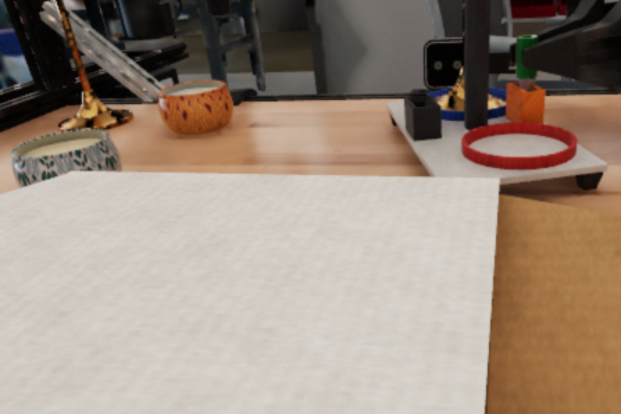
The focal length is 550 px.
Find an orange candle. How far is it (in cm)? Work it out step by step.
Position in the image: (181, 116)
Edge pixels: (159, 113), (233, 102)
Apparent size = sqrt((233 - 159)**2 + (113 - 102)**2) = 75 px
Actual size ~ 6.1 cm
Distance = focal length * actual size / apparent size = 550 * 6.1 / 75 = 44.7 cm
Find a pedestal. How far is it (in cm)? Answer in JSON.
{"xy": [516, 149], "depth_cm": 34.3}
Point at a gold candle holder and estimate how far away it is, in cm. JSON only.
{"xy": [89, 113], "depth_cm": 51.8}
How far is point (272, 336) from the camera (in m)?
0.14
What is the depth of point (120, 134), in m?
0.50
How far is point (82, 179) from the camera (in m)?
0.24
